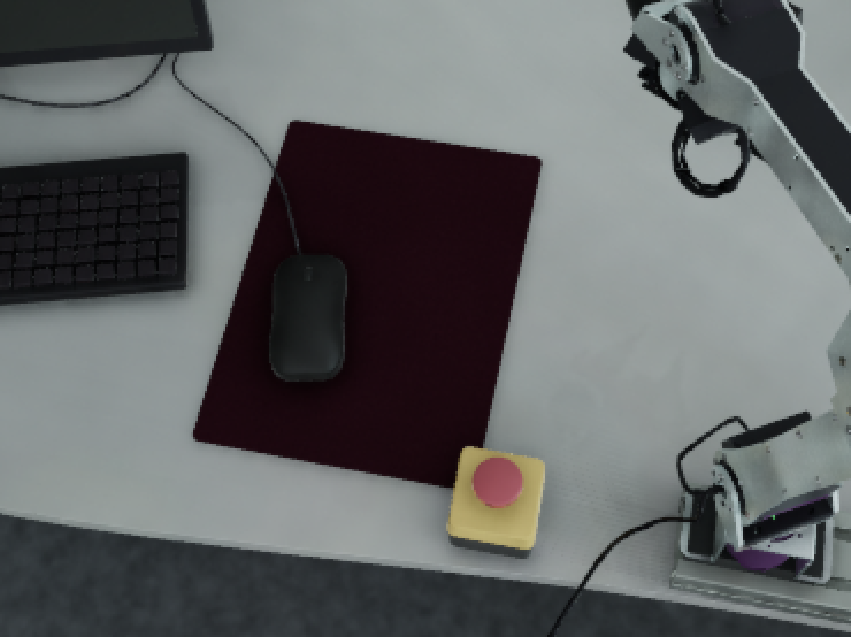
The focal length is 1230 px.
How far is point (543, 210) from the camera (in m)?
1.195
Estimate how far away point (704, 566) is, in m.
0.984
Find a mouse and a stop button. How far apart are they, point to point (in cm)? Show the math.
Mouse: pixel (320, 304), depth ≈ 110.0 cm
Stop button: pixel (481, 516), depth ≈ 98.7 cm
Offset across the image ≈ 21.6 cm
Depth offset = 110.0 - 98.7 = 11.3 cm
Distance = sqrt(offset across the image^2 + depth offset^2) = sqrt(21.6^2 + 11.3^2) = 24.4 cm
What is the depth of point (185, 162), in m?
1.210
